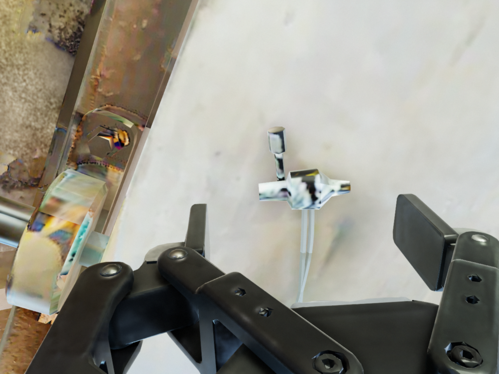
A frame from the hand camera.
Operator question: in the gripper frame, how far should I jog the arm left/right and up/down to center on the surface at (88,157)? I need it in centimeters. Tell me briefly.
Go 13.7 centimeters left and 2.3 centimeters down.

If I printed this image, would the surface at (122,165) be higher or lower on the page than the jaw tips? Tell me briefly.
The surface at (122,165) is higher in the image.

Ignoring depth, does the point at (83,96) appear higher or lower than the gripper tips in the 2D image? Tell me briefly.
In the 2D image, the point at (83,96) appears higher than the gripper tips.

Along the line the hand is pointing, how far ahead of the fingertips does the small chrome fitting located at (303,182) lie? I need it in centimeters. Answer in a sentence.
Depth-wise, along the approach, the small chrome fitting located at (303,182) lies in front of the fingers by 5.2 centimeters.

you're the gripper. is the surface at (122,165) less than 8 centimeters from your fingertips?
No.

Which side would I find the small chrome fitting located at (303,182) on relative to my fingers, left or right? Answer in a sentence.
In the photo, the small chrome fitting located at (303,182) is found to the right of the gripper.

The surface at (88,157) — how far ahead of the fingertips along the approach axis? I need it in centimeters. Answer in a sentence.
For the fingertips to be even with the surface at (88,157), the arm must advance 15.3 centimeters.

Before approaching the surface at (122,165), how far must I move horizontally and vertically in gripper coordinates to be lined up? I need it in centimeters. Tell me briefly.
It's 11.2 centimeters left and 3.0 centimeters down.

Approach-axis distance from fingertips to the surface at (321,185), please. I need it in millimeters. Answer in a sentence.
Counting only the direction the gripper points, the surface at (321,185) is ahead of the jaw tips by 50 millimeters.

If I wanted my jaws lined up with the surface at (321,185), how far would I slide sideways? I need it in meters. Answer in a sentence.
The arm's lateral step to align the jaws with the surface at (321,185) is 0.021 meters right.

